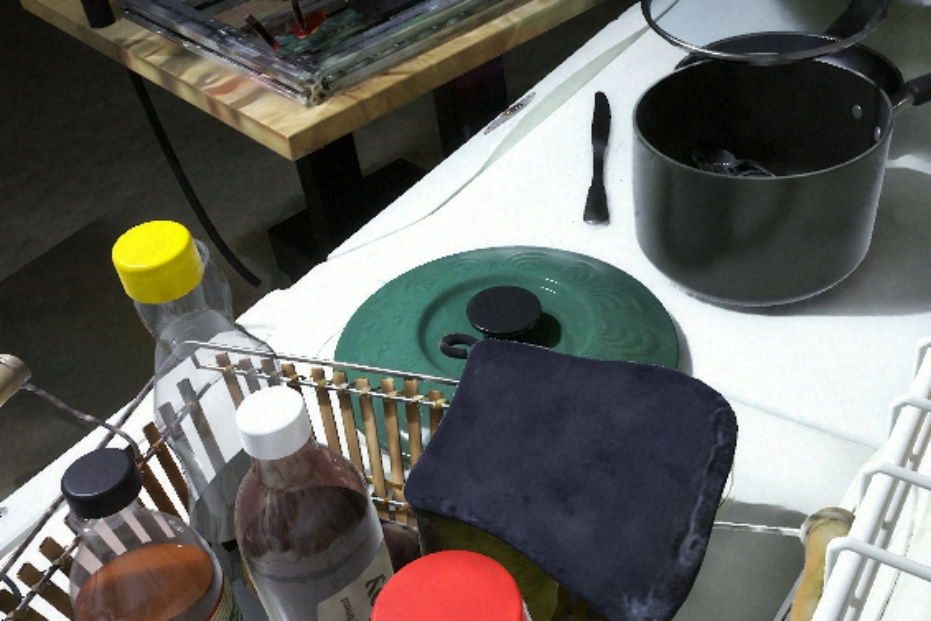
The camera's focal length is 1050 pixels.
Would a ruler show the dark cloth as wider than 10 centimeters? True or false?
true

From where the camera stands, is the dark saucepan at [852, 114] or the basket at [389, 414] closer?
basket

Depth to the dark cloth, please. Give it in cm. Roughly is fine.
55

